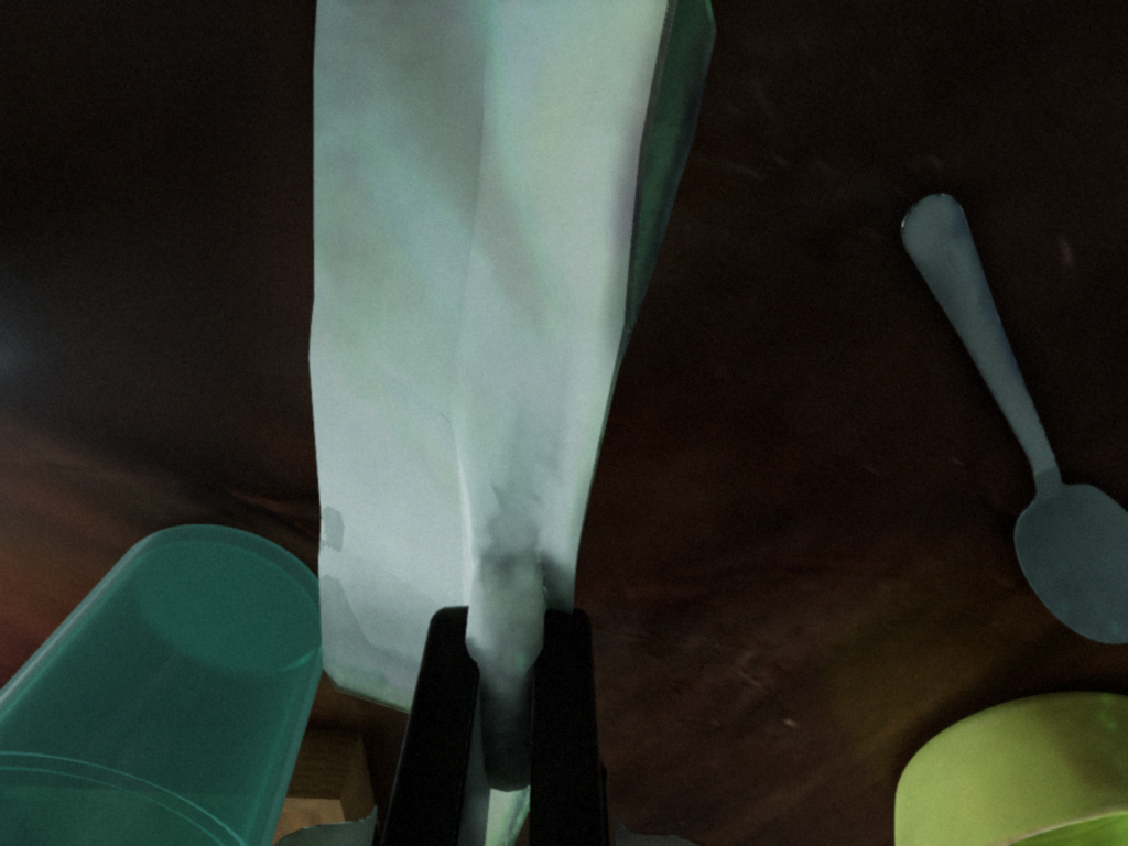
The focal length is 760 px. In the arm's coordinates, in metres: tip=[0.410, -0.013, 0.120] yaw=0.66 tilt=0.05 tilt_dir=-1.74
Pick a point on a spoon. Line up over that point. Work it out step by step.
Spoon: pixel (1065, 574)
Going straight down, the gripper lands at: (549, 333)
Error right in the image: about 0.139 m
Error up in the image: about -0.064 m
Image right, in the arm's axes = (cos(yaw), sin(yaw)) = (cos(0.66), sin(0.66)) = (0.790, 0.613)
Image up, in the arm's axes = (-sin(yaw), cos(yaw)) = (-0.613, 0.790)
Move = error right * image right + error up * image up = 0.139 * (0.790, 0.613) + (-0.064) * (-0.613, 0.790) = (0.149, 0.035) m
New position = tip + move = (0.410, -0.013) + (0.149, 0.035) = (0.559, 0.022) m
Distance to move = sqrt(0.149^2 + 0.035^2) = 0.153 m
Lined up before the move (within 0.02 m)? 0.153 >= 0.02, so no
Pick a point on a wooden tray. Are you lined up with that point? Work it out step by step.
Wooden tray: pixel (356, 809)
Going straight down, the gripper lands at: (549, 333)
Error right in the image: about -0.068 m
Error up in the image: about -0.176 m
Image right, in the arm's axes = (cos(yaw), sin(yaw)) = (cos(0.66), sin(0.66)) = (0.790, 0.613)
Image up, in the arm's axes = (-sin(yaw), cos(yaw)) = (-0.613, 0.790)
Move = error right * image right + error up * image up = -0.068 * (0.790, 0.613) + (-0.176) * (-0.613, 0.790) = (0.054, -0.181) m
New position = tip + move = (0.410, -0.013) + (0.054, -0.181) = (0.464, -0.194) m
Distance to move = sqrt(0.054^2 + (-0.181)^2) = 0.189 m
Lined up (within 0.02 m)? 0.189 >= 0.02, so no
